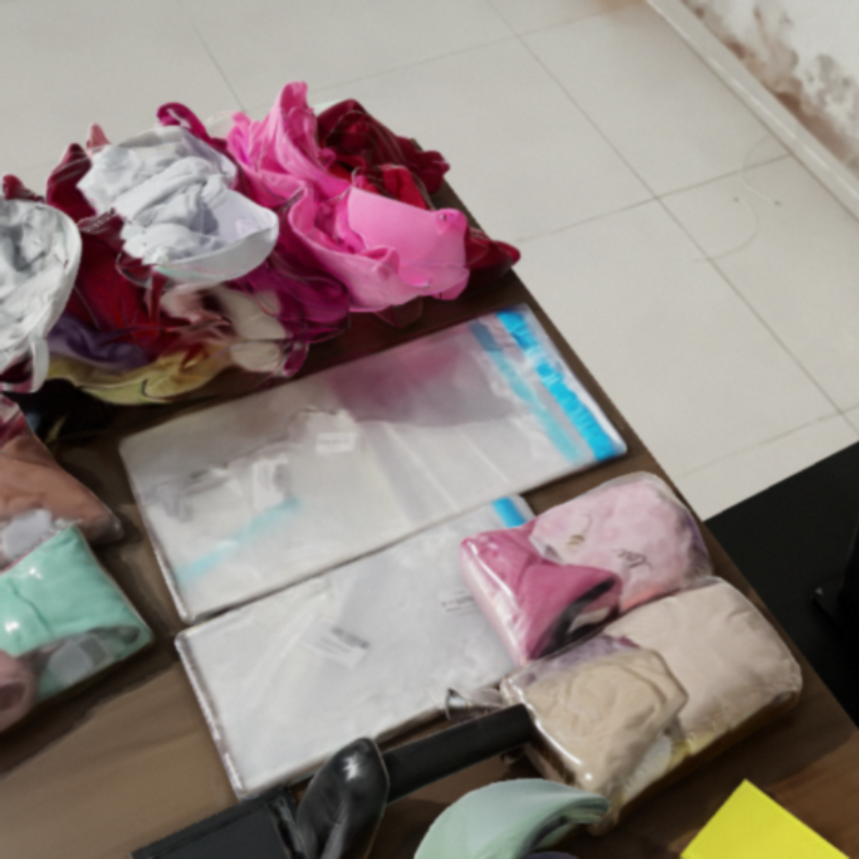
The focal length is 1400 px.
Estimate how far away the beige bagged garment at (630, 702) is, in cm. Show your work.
True size ≈ 19.9 cm
Edges: (535, 767), (762, 615)
Size in the image = √((762 - 535)² + (767 - 615)²) = 273 px
Depth = focal length · true size / size in the image = 1400 · 19.9 / 273 = 102.1 cm
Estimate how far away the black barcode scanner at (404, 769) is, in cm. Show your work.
True size ≈ 16.0 cm
Edges: (300, 837), (498, 710)
Size in the image = √((498 - 300)² + (837 - 710)²) = 235 px
Depth = focal length · true size / size in the image = 1400 · 16.0 / 235 = 95.3 cm
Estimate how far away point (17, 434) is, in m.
1.137
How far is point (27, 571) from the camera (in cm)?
105.5
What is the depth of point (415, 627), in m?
1.081
